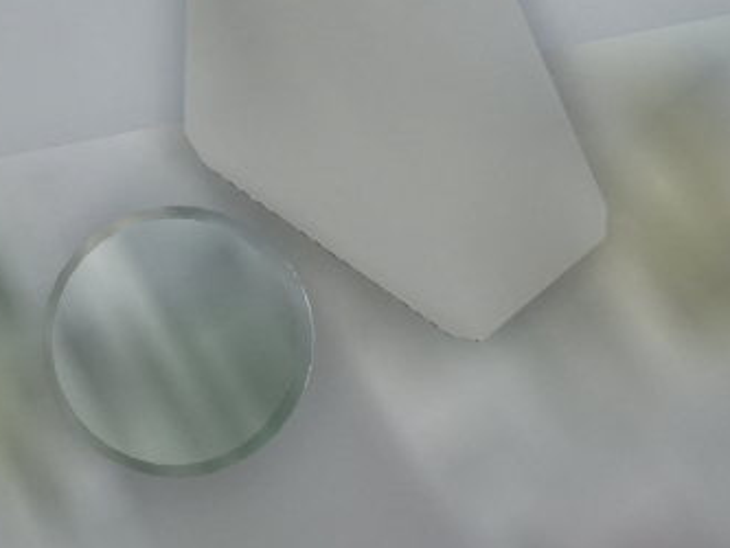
How far are the pale pentagonal slab at x=389, y=132 and the small glass jar at x=147, y=364 from each other?
~7.7 centimetres

If I drew a straight line from the surface at x=678, y=174 to the surface at x=325, y=340, how long would it be?
Best guess: 8.5 centimetres.

camera to the small glass jar at x=147, y=364 distance pls
Roughly 31.9 centimetres from the viewpoint.

The surface at x=367, y=351 is how far from the surface at x=384, y=529?
3.9 centimetres

